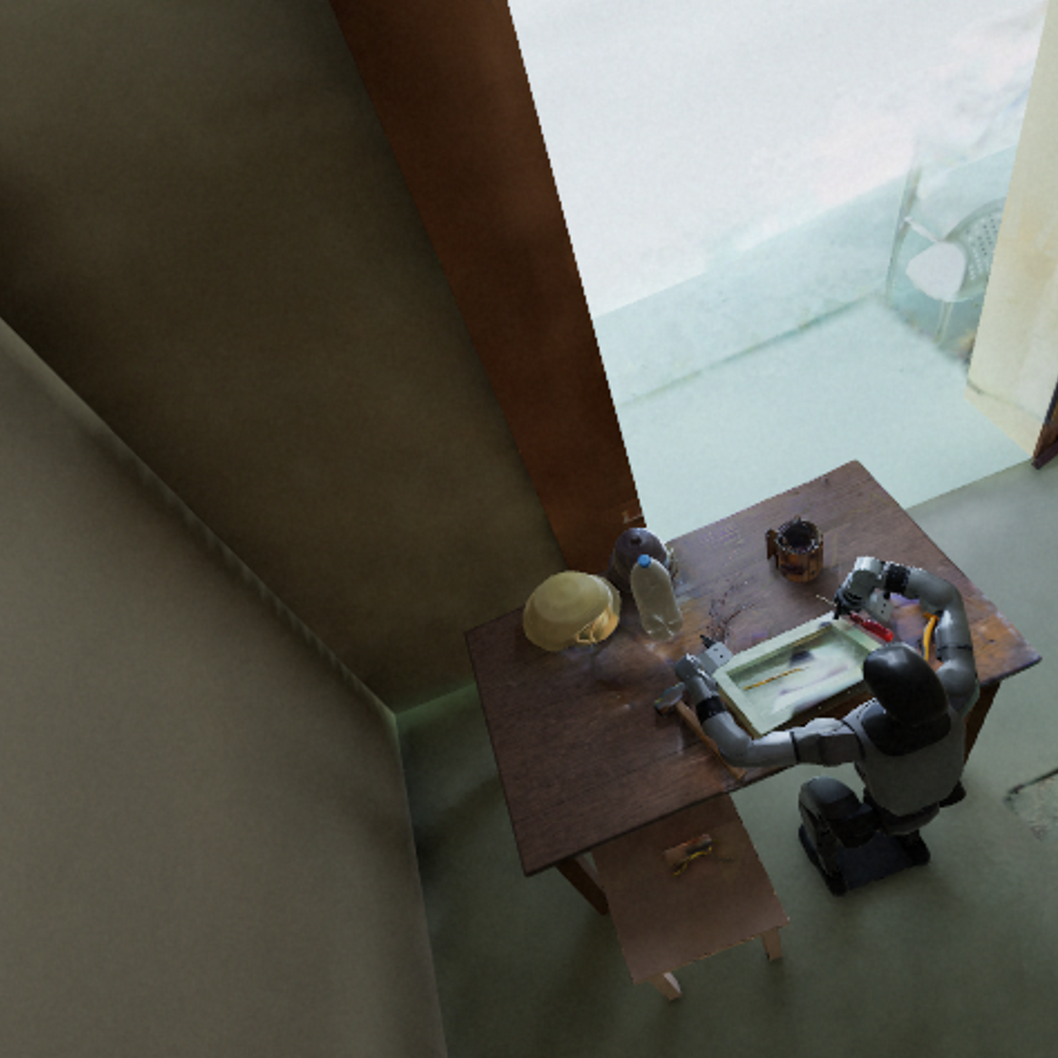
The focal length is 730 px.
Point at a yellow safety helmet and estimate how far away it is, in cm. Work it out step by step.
Location: (560, 622)
Edges: (523, 611), (619, 611)
Size in the image = 619 - 523 = 96 px
Actual size ≈ 26.7 cm
Distance = focal length * actual size / size in the image = 730 * 26.7 / 96 = 203.0 cm
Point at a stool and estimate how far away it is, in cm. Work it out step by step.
Location: (728, 909)
Edges: (615, 930), (764, 871)
Size in the image = sqrt((764 - 615)^2 + (930 - 871)^2) = 160 px
Actual size ≈ 38.8 cm
Distance = focal length * actual size / size in the image = 730 * 38.8 / 160 = 177.0 cm
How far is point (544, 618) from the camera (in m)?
1.999
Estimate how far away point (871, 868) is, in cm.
216.8
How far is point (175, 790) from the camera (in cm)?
145.3
